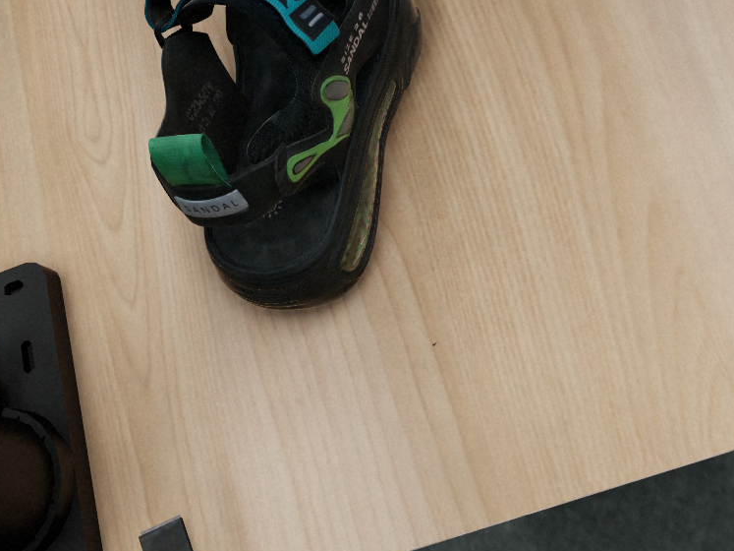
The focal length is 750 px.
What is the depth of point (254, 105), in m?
0.327
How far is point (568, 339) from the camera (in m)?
0.301
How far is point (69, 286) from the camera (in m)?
0.356
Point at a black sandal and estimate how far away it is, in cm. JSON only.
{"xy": [267, 157], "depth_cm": 26.2}
